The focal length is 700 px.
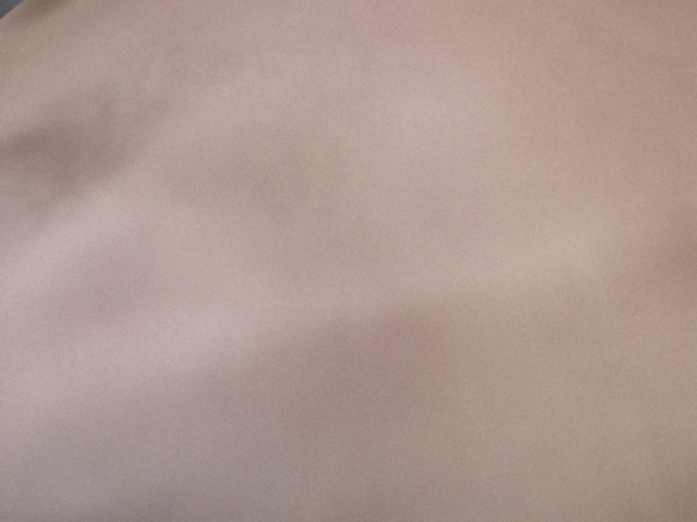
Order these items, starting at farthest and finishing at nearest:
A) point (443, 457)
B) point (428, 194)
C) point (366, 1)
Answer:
point (366, 1) > point (428, 194) > point (443, 457)

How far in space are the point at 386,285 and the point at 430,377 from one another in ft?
0.037

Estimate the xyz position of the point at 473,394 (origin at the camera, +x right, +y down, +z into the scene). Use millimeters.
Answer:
(11, 12, 61)

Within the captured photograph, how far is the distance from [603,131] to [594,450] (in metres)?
0.038

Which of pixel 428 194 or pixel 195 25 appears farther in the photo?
pixel 195 25

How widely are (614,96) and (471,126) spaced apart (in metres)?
0.017

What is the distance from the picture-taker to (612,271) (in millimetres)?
67

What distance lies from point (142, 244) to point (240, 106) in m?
0.026

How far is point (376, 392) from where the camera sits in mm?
61

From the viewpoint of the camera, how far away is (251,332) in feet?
0.215

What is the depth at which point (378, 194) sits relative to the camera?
0.078 meters

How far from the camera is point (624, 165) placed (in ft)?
0.244

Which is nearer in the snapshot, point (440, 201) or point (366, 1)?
point (440, 201)

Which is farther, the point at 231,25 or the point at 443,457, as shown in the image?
the point at 231,25

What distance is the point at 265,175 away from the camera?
8.0cm

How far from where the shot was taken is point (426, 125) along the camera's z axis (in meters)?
0.084

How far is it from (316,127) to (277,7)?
0.028m

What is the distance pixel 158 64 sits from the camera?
9.7 centimetres

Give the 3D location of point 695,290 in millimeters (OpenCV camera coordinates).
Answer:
(32, 3, 64)

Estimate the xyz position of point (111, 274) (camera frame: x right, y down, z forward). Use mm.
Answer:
(-24, 1, 70)

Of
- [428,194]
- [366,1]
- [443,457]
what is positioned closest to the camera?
[443,457]

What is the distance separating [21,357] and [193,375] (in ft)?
0.053

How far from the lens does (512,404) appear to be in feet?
0.197
